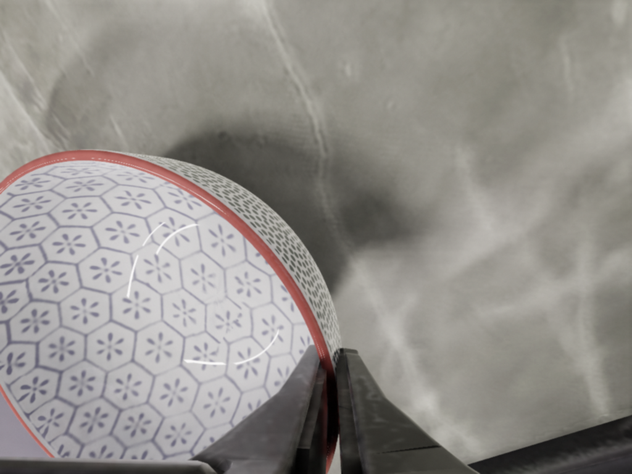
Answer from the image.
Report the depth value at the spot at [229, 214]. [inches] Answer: roughly 4.7 inches
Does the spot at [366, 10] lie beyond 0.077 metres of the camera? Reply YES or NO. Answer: YES
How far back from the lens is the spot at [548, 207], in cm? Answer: roughly 14.8 centimetres
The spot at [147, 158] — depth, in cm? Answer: roughly 12.7 centimetres
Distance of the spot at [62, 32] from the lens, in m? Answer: roughly 0.173 metres
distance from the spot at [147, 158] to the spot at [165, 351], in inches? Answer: roughly 3.7 inches
